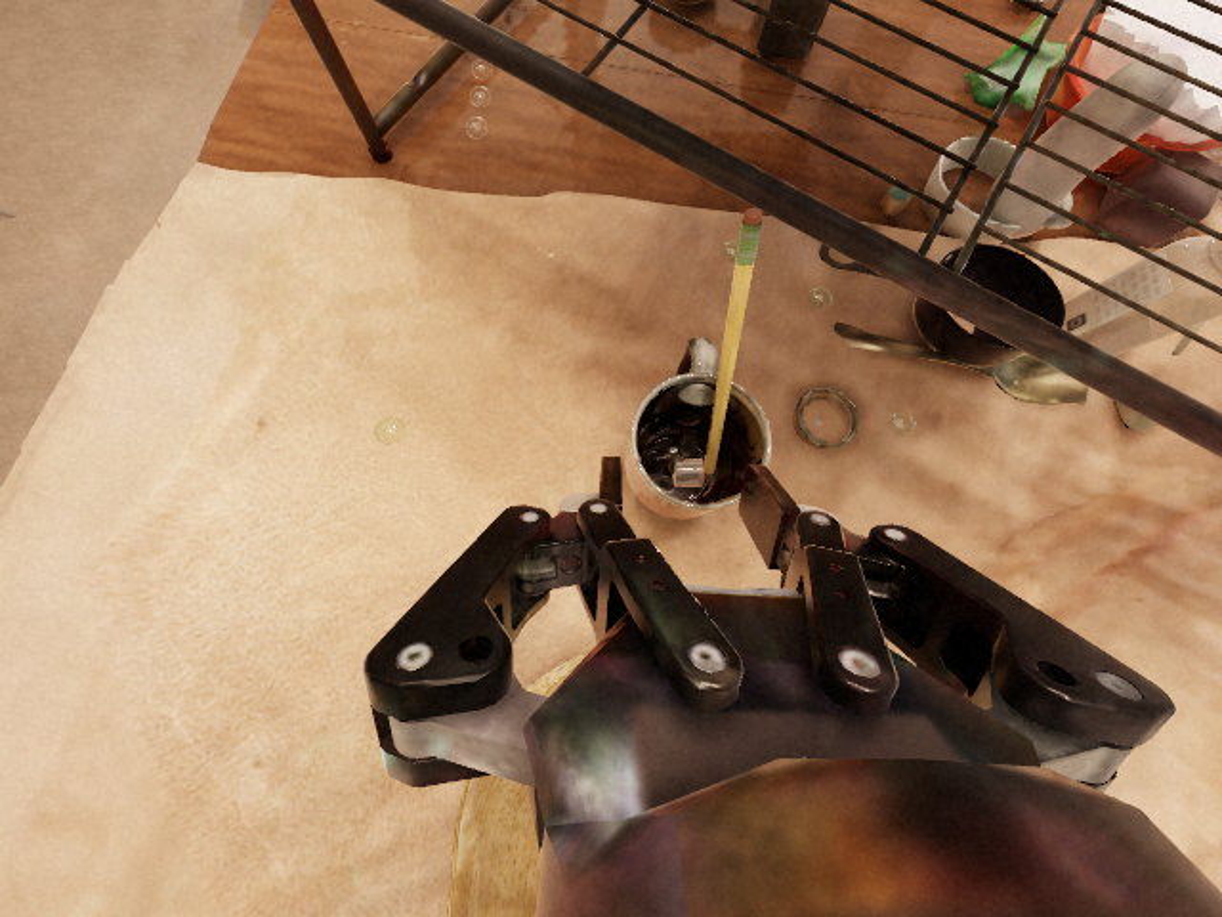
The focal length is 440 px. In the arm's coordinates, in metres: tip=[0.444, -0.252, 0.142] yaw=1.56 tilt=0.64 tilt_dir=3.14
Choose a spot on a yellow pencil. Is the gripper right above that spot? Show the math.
Yellow pencil: pixel (734, 318)
Spot straight below the gripper: (641, 517)
Error right in the picture ≈ 0.026 m
Error up in the picture ≈ 0.076 m
Picture right, in the arm's axes = (cos(yaw), sin(yaw)) = (cos(1.56), sin(1.56)) = (0.011, 1.000)
Picture up, in the arm's axes = (-sin(yaw), cos(yaw)) = (-1.000, 0.011)
Move = error right × picture right + error up × picture up = 0.026 × (0.011, 1.000) + 0.076 × (-1.000, 0.011) = (-0.076, 0.027) m
New position = tip + move = (0.444, -0.252) + (-0.076, 0.027) = (0.368, -0.225) m
Distance to move = √((-0.076)² + 0.027²) = 0.081 m
Lined up (within 0.02 m)? 0.081 ≥ 0.02, so no
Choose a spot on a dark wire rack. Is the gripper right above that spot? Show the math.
Dark wire rack: pixel (905, 266)
Spot straight below the gripper: (641, 517)
Error right in the picture ≈ 0.101 m
Error up in the picture ≈ 0.101 m
Picture right, in the arm's axes = (cos(yaw), sin(yaw)) = (cos(1.56), sin(1.56)) = (0.011, 1.000)
Picture up, in the arm's axes = (-sin(yaw), cos(yaw)) = (-1.000, 0.011)
Move = error right × picture right + error up × picture up = 0.101 × (0.011, 1.000) + 0.101 × (-1.000, 0.011) = (-0.100, 0.102) m
New position = tip + move = (0.444, -0.252) + (-0.100, 0.102) = (0.344, -0.150) m
Distance to move = √((-0.100)² + 0.102²) = 0.143 m
Lined up (within 0.02 m)? 0.143 ≥ 0.02, so no
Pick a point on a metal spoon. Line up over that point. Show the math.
Metal spoon: pixel (1028, 390)
Spot straight below the gripper: (641, 517)
Error right in the picture ≈ 0.294 m
Error up in the picture ≈ 0.109 m
Picture right, in the arm's axes = (cos(yaw), sin(yaw)) = (cos(1.56), sin(1.56)) = (0.011, 1.000)
Picture up, in the arm's axes = (-sin(yaw), cos(yaw)) = (-1.000, 0.011)
Move = error right × picture right + error up × picture up = 0.294 × (0.011, 1.000) + 0.109 × (-1.000, 0.011) = (-0.106, 0.295) m
New position = tip + move = (0.444, -0.252) + (-0.106, 0.295) = (0.338, 0.043) m
Distance to move = √((-0.106)² + 0.295²) = 0.313 m
Already lined up (within 0.02 m)? 0.313 ≥ 0.02, so no
